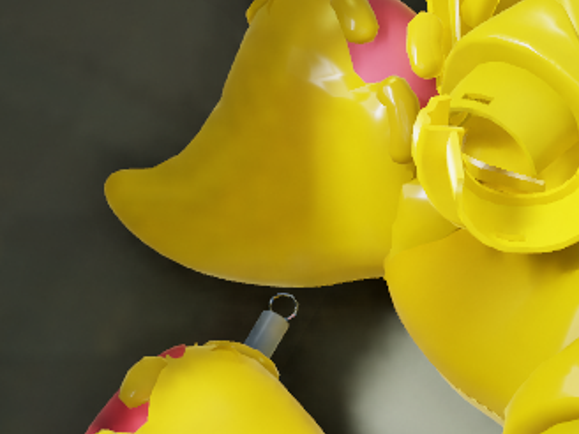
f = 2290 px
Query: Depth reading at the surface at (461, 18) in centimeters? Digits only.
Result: 38.4
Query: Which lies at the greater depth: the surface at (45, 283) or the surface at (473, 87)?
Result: surface at (45, 283)
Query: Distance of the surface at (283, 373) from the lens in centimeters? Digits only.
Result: 39.4
